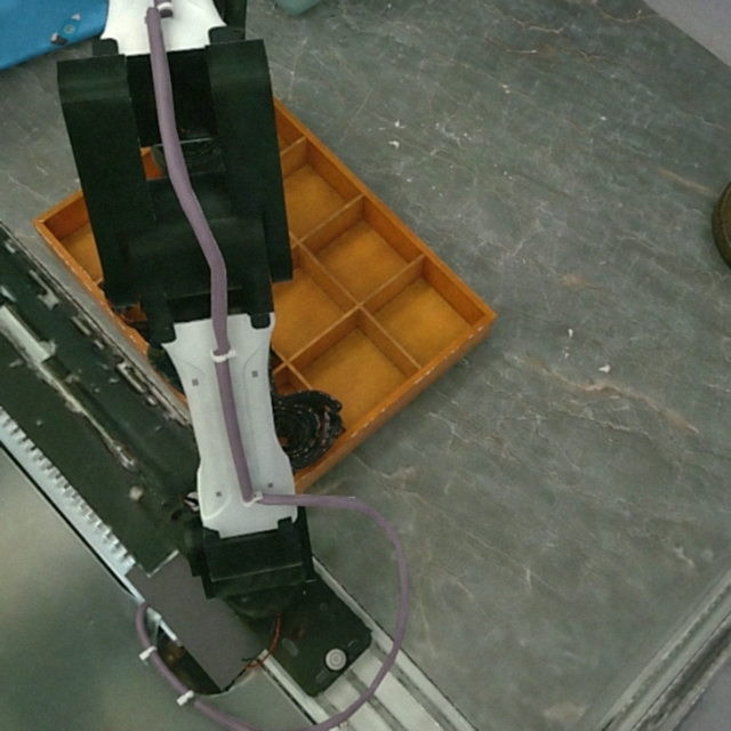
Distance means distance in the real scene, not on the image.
The distance of the spot at pixel (x=362, y=338) from the spot at pixel (x=680, y=152) is about 412 millimetres.
The z-distance from the camera to the spot at pixel (x=559, y=714) is 721 millimetres.
Ranking the spot at pixel (x=680, y=152) and the spot at pixel (x=39, y=675) by depth, the farther comes out as the spot at pixel (x=680, y=152).
In this image, the depth of the spot at pixel (x=362, y=338) is roughly 829 millimetres.
Comparing the spot at pixel (x=268, y=422) and the spot at pixel (x=163, y=655), the smaller distance from the camera belongs to the spot at pixel (x=268, y=422).
From the spot at pixel (x=559, y=714) to the spot at pixel (x=268, y=422) it is 389 millimetres.
The estimated depth of the spot at pixel (x=112, y=7) from the camera is 410 millimetres.
